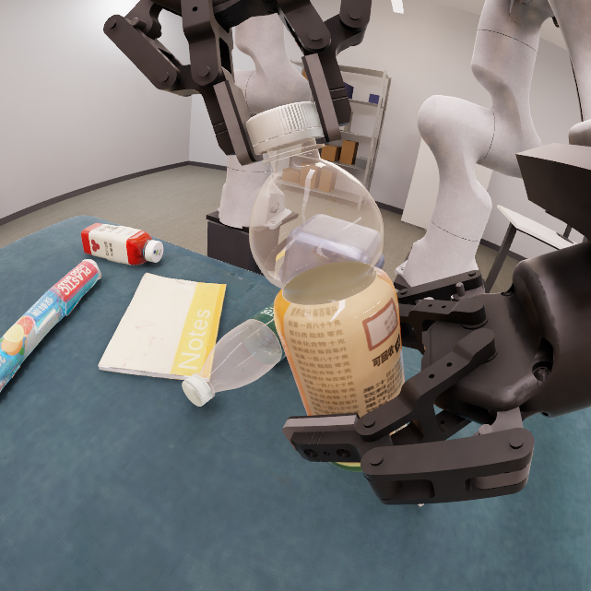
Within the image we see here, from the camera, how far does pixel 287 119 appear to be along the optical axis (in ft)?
0.331

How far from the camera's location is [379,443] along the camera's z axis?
0.343 ft

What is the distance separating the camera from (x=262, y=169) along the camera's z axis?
67.5cm

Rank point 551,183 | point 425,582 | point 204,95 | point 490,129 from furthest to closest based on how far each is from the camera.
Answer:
point 490,129, point 425,582, point 204,95, point 551,183

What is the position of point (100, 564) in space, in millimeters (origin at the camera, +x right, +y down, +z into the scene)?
(-157, 224, 146)

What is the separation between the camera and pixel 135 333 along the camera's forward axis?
1.233 ft

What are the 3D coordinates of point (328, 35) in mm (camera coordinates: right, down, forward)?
(14, -101, 89)

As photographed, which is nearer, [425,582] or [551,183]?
[551,183]

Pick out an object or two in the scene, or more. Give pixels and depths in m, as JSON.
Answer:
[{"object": "clear water bottle", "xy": [259, 336], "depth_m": 0.335}, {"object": "red bottle", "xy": [103, 242], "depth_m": 0.508}, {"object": "juice bottle", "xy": [297, 204], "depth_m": 0.106}, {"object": "notebook", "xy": [154, 322], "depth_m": 0.401}]

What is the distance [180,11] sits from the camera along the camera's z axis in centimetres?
8.8

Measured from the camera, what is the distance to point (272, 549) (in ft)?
0.648

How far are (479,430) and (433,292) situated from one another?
0.112 m

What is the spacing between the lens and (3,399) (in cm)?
23.8

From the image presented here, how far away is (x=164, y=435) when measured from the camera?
0.272m

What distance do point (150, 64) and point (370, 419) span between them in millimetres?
175

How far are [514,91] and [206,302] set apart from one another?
2.005 ft

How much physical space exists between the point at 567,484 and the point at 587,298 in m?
0.407

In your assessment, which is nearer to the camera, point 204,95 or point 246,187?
point 204,95
